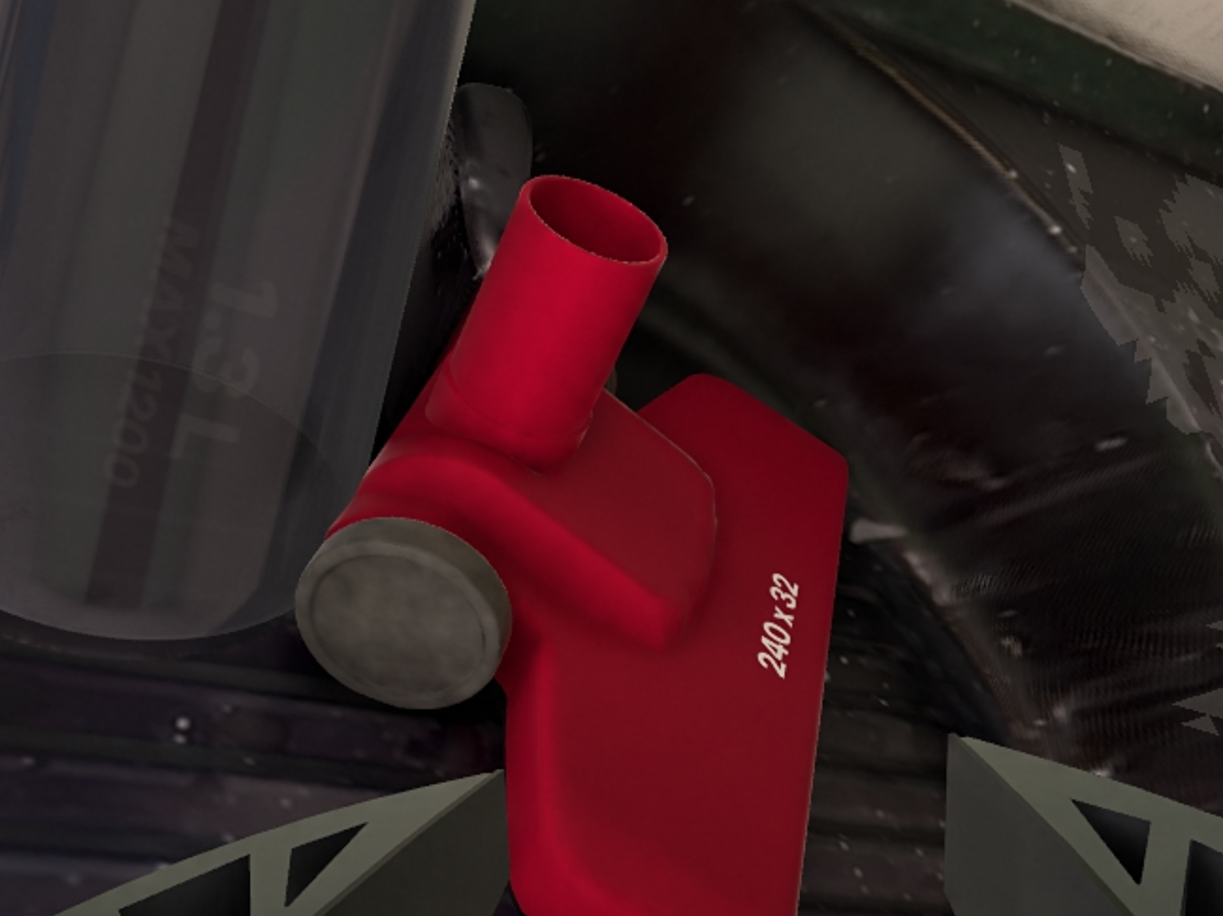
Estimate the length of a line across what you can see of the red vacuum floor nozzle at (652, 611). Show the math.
Actual size ≈ 14.2 cm
Endpoints: (378, 455), (821, 708)
Size in the image = √((821 − 378)² + (708 − 455)²) = 510 px
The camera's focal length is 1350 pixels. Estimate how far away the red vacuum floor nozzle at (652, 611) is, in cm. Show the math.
Distance = focal length × actual size ÷ size in the image = 1350 × 14.2 ÷ 510 = 37.6 cm
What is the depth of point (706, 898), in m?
0.31
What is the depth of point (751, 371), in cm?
53.8
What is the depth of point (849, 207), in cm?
51.7
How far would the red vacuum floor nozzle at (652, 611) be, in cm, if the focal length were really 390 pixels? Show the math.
Distance = focal length × actual size ÷ size in the image = 390 × 14.2 ÷ 510 = 10.9 cm
